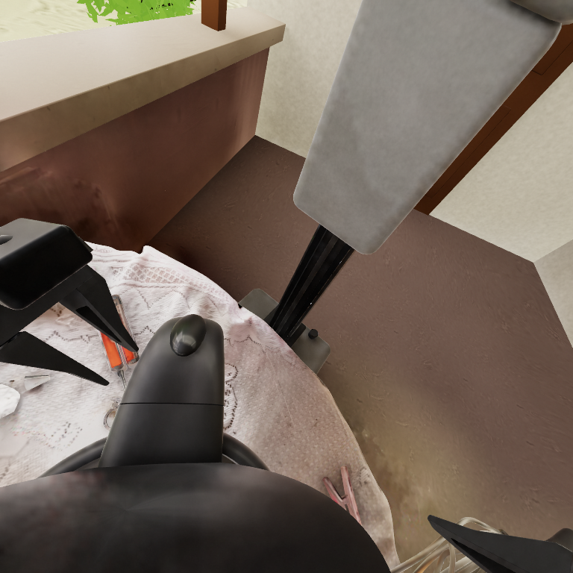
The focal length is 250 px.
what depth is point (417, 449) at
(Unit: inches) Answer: Estimated at 46.2 inches.
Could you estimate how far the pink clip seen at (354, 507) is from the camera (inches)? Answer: Its depth is about 11.4 inches.
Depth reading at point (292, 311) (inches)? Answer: Roughly 33.2 inches.
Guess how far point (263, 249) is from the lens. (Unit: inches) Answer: Estimated at 63.0 inches.
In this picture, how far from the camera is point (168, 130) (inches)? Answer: About 45.9 inches.
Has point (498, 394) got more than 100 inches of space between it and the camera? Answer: no
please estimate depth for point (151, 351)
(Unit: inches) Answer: 4.3 inches.
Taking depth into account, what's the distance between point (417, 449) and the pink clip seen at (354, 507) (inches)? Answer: The distance is about 45.4 inches.
